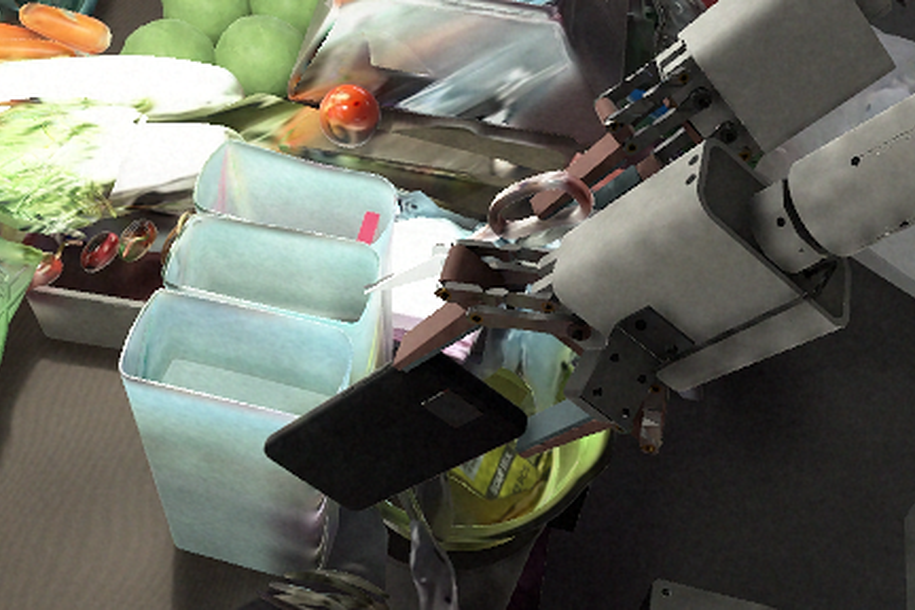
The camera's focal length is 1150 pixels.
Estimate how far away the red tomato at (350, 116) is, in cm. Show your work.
Real size ≈ 6.0 cm
Edges: (350, 84), (350, 146)
Apparent size = 146 - 84 = 62 px
Depth = focal length * real size / apparent size = 1150 * 6.0 / 62 = 111.3 cm
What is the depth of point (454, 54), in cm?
109.4
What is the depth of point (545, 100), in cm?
111.7
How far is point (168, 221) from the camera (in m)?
1.111
